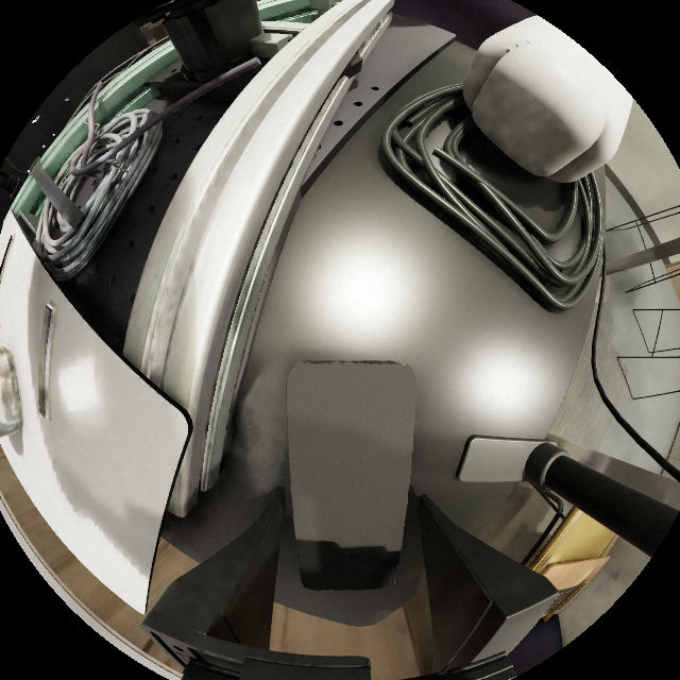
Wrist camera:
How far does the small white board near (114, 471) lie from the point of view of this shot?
6.8cm
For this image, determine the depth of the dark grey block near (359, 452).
9.8cm
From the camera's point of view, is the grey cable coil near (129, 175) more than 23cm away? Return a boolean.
False
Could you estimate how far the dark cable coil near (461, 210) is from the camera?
12.0cm
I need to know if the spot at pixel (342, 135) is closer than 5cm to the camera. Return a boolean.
False
